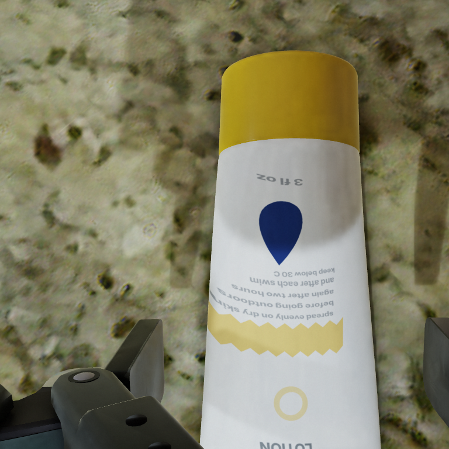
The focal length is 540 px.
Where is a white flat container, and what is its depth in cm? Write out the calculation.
Position in the image: (287, 307)
Endpoints: (209, 293), (368, 293)
Span in the image = 368 - 209 = 159 px
Actual span ~ 4.7 cm
Depth = focal length * actual span / span in the image = 540 * 4.7 / 159 = 16.0 cm
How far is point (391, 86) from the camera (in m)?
0.19
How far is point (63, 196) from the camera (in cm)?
17.9
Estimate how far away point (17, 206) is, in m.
0.18
